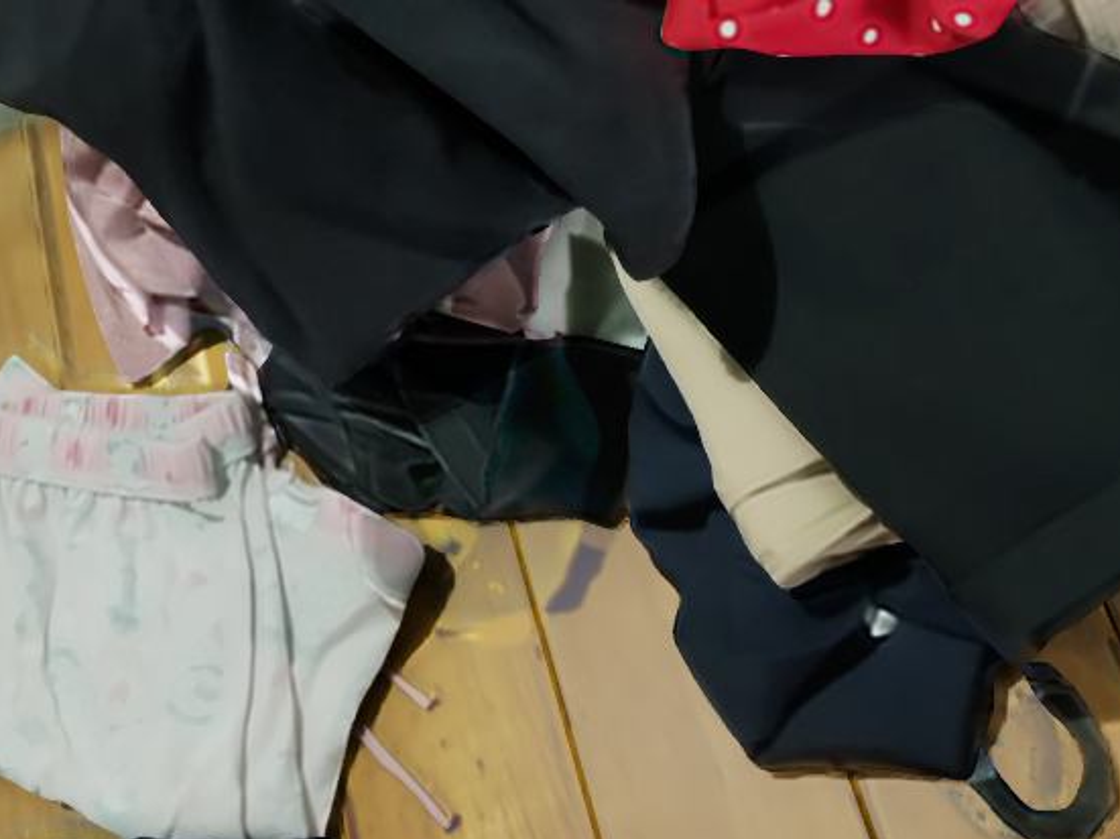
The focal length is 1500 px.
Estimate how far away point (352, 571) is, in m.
0.62
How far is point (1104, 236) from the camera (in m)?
0.45
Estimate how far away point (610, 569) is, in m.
0.60
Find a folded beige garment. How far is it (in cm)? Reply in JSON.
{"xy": [779, 492], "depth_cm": 49.9}
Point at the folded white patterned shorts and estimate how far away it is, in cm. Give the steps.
Position in the image: (139, 689)
Opposite edges: (142, 394), (150, 836)
Span in the image = √((150 − 142)² + (836 − 394)²) = 442 px
Physical span ≈ 19.4 cm
Distance from the camera = focal length × physical span ÷ span in the image = 1500 × 19.4 ÷ 442 = 65.8 cm
